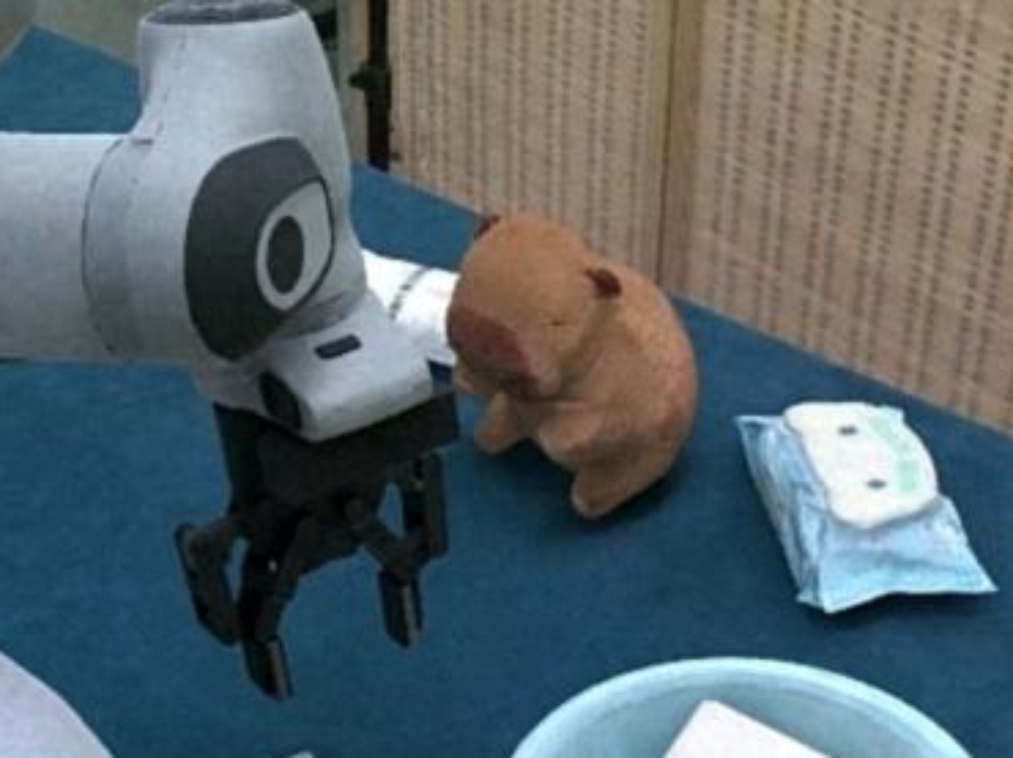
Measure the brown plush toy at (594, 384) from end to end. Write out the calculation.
Actual size ≈ 17.6 cm
Edges: (452, 295), (684, 440)
Size in pixels = sqrt((684 - 452)^2 + (440 - 295)^2) = 274 px
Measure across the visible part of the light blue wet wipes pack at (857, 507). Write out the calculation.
Actual size ≈ 10.4 cm
Edges: (778, 536), (936, 479)
Size in pixels = sqrt((936 - 778)^2 + (536 - 479)^2) = 168 px
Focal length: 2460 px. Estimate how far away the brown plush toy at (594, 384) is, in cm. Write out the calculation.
Depth = focal length * actual size / size in pixels = 2460 * 17.6 / 274 = 158.0 cm
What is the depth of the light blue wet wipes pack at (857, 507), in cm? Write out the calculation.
Depth = focal length * actual size / size in pixels = 2460 * 10.4 / 168 = 152.3 cm
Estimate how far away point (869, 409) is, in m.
1.581
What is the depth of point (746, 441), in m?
1.613
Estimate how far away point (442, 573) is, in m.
1.520
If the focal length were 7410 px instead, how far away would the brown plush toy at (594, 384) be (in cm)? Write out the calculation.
Depth = focal length * actual size / size in pixels = 7410 * 17.6 / 274 = 476.0 cm
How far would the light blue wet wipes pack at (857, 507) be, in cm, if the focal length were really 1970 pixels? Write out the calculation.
Depth = focal length * actual size / size in pixels = 1970 * 10.4 / 168 = 122.0 cm
